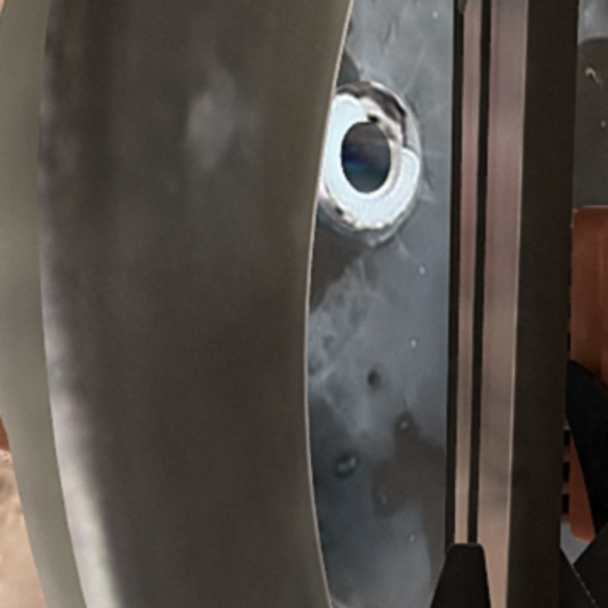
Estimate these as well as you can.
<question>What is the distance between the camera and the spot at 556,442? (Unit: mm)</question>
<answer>That's 91 mm.</answer>
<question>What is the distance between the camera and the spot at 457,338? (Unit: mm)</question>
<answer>That's 223 mm.</answer>
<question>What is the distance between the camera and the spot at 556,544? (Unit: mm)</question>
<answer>That's 91 mm.</answer>
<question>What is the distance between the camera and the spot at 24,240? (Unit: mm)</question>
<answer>That's 168 mm.</answer>
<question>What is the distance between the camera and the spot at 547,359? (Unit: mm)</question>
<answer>That's 92 mm.</answer>
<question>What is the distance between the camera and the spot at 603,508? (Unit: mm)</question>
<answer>That's 375 mm.</answer>
